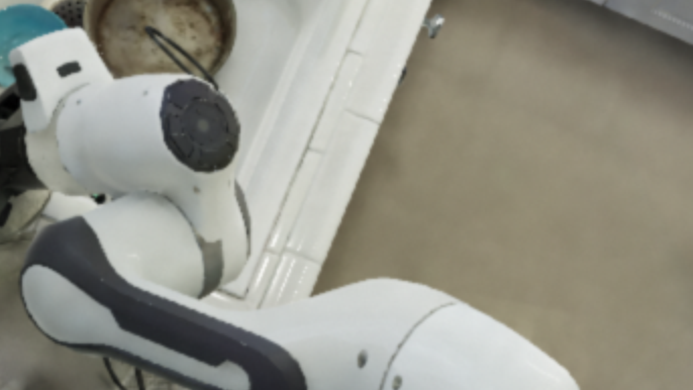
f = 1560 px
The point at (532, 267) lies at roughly 2.51 m from the camera.
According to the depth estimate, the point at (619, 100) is 2.60 m from the camera.
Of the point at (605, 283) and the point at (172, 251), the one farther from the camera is the point at (605, 283).
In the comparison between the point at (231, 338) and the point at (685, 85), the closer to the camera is the point at (231, 338).
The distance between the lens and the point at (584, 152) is 2.57 m.
